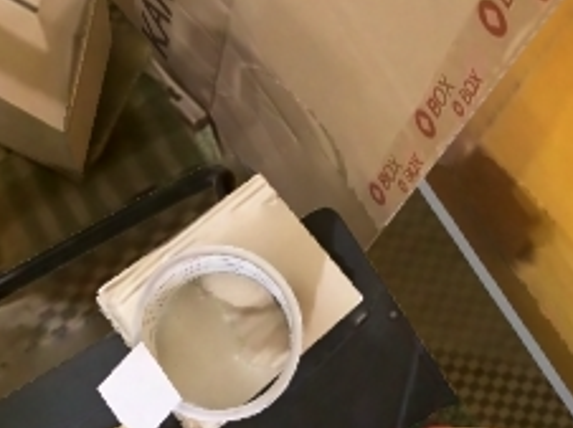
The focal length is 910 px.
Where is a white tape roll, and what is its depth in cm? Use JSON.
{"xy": [143, 414], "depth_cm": 49.0}
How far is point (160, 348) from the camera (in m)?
0.568
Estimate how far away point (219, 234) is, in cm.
58.4
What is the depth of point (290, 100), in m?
0.679
